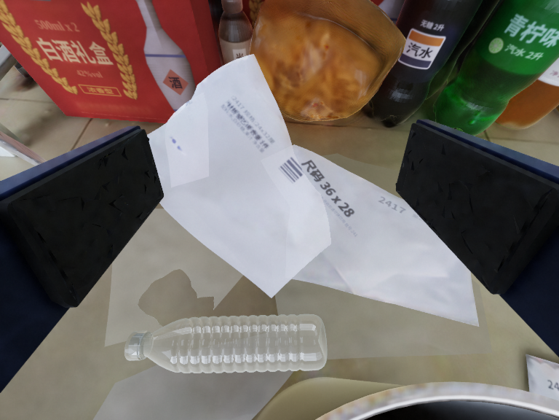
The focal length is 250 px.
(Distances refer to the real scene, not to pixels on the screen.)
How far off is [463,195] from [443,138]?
0.02 meters

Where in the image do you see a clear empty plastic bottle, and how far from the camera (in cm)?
(243, 337), 27.0 cm

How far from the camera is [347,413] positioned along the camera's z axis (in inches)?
3.24

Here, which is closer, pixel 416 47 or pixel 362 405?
pixel 362 405

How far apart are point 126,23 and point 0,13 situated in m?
0.18

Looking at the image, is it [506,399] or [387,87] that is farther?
[387,87]

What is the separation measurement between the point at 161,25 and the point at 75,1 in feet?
0.35

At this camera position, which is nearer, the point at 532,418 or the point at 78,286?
the point at 78,286

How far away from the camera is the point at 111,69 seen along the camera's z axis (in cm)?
40.8

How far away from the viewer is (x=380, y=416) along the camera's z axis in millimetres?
286

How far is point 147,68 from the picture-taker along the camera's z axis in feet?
1.31

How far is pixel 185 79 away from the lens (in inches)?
16.23

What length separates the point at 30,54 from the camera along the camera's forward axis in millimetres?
395

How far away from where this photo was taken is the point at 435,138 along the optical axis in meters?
0.07

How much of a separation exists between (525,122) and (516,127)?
1.6 centimetres

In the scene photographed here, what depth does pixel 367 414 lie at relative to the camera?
0.270 feet

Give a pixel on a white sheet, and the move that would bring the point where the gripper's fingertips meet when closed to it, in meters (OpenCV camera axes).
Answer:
[220,179], offset (-0.083, -0.025, 0.257)

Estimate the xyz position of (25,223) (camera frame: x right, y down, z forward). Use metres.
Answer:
(-0.043, 0.002, 0.042)

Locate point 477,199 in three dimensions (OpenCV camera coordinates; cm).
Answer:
(4.5, -0.2, 5.7)
